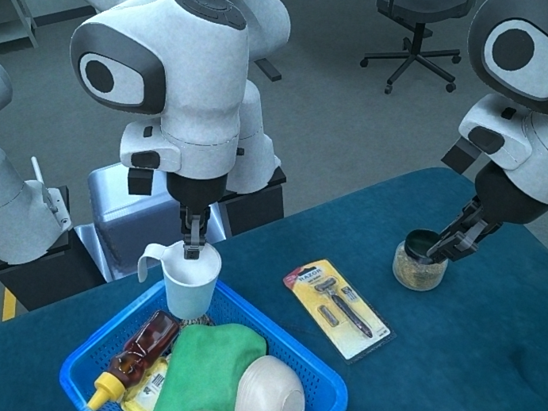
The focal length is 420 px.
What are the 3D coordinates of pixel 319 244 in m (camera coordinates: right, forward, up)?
(0.092, 0.849, -0.080)

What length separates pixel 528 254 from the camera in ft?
2.633

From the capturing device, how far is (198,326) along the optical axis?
1.936ft

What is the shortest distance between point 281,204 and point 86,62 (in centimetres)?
66.8

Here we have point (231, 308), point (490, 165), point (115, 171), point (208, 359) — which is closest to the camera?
point (490, 165)

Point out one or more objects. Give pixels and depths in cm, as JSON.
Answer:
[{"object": "cup", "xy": [194, 274], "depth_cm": 63.9}, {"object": "clear jar", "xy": [408, 273], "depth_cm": 72.9}, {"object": "green cloth", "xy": [199, 397], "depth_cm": 53.4}, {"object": "yellow razor package", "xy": [357, 330], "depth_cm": 70.7}, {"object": "brown bottle", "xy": [163, 324], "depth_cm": 63.6}]

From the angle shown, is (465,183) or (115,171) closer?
(465,183)

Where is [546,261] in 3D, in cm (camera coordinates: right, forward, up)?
(50.9, 78.9, -10.5)

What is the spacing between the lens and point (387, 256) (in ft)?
2.684

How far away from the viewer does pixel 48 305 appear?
2.572 ft

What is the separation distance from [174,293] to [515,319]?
56.9cm

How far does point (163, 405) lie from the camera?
54.1cm

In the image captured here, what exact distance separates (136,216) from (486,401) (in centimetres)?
74.3

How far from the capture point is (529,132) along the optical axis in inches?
15.03

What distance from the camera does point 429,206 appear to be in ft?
2.968

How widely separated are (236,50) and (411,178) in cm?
68.2

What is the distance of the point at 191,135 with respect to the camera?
0.432 meters
